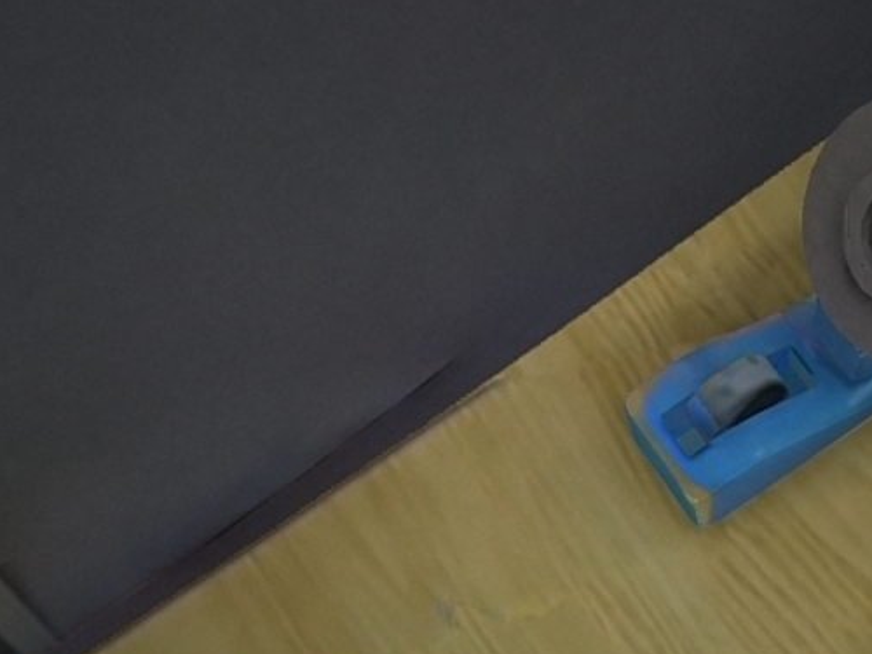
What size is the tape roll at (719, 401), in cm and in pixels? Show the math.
Real size ~ 3.8 cm
Edges: (689, 420), (776, 372)
Size in the image = sqrt((776 - 689)**2 + (420 - 372)**2) = 99 px
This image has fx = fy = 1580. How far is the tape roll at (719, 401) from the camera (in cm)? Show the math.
Distance = focal length * real size / size in the image = 1580 * 3.8 / 99 = 60.6 cm
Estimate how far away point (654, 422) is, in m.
0.621
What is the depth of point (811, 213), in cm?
36.6
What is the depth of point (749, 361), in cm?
61.4
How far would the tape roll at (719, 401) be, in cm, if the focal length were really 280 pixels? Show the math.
Distance = focal length * real size / size in the image = 280 * 3.8 / 99 = 10.7 cm
